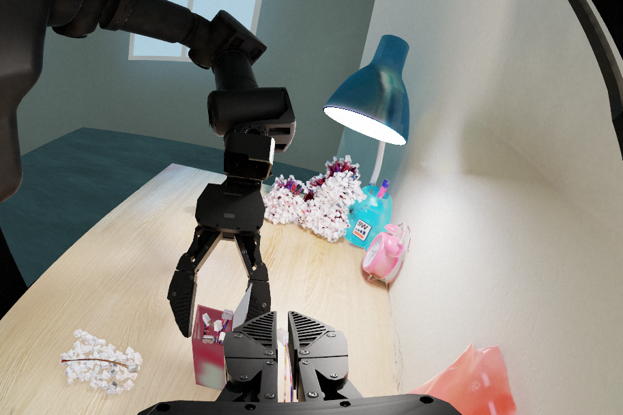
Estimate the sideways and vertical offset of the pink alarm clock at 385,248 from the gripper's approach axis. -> Right 18.9 cm / up 3.7 cm
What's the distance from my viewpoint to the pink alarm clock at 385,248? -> ~47.3 cm
